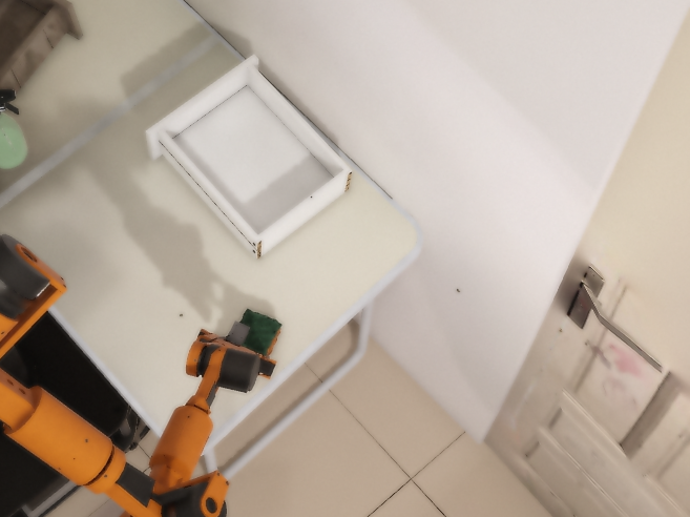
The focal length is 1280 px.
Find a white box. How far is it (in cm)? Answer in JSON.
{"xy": [217, 135], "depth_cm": 238.3}
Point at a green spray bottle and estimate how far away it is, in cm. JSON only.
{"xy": [5, 137], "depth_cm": 230.4}
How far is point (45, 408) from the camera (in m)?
1.465
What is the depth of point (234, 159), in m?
2.366
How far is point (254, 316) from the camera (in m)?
2.220
